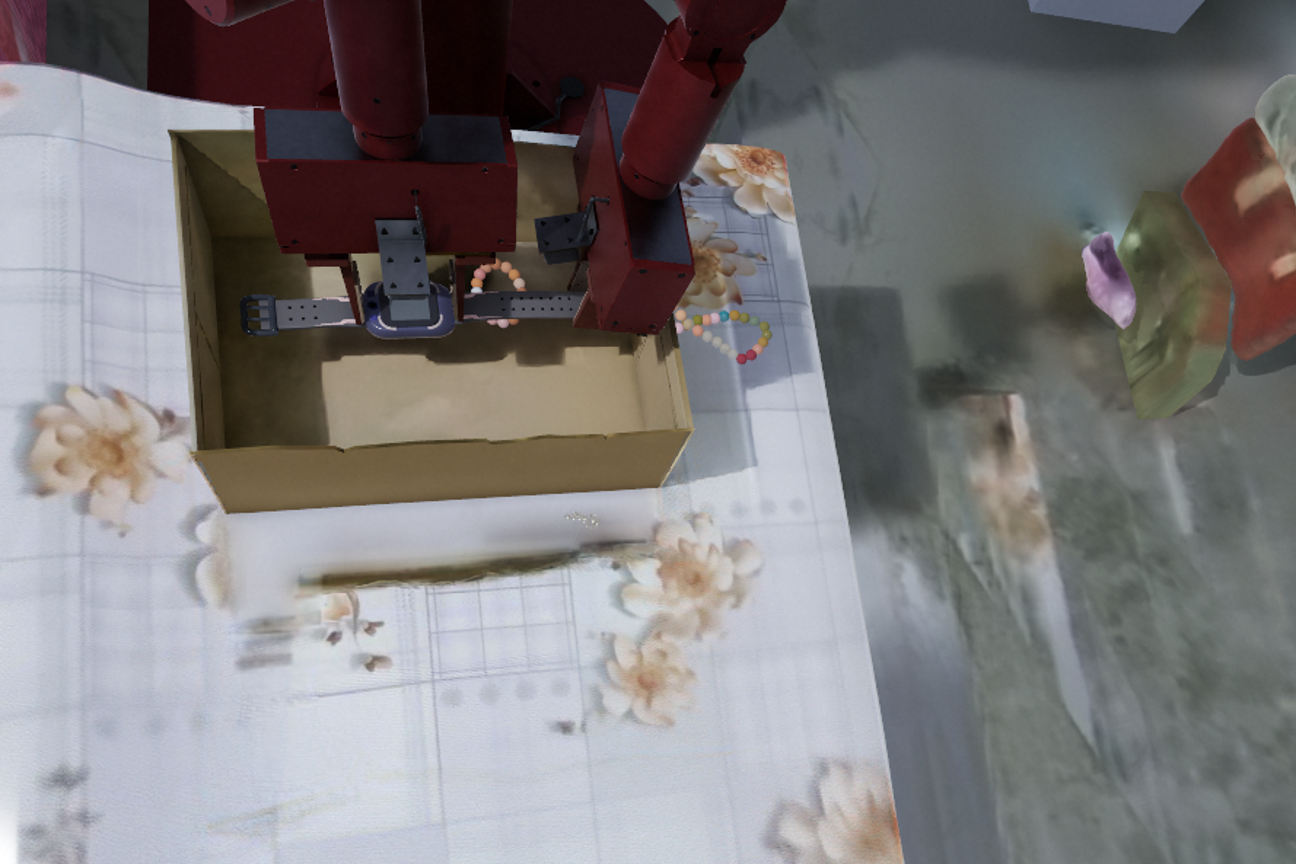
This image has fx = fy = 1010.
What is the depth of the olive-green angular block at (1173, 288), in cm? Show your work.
Physical size ~ 34.6 cm
Opposite edges: (1173, 192), (1173, 412)
Size in the image = 412 - 192 = 220 px
Depth = focal length * physical size / size in the image = 1010 * 34.6 / 220 = 158.8 cm
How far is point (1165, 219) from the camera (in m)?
1.565
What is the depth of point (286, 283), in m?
0.771
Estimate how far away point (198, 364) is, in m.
0.649
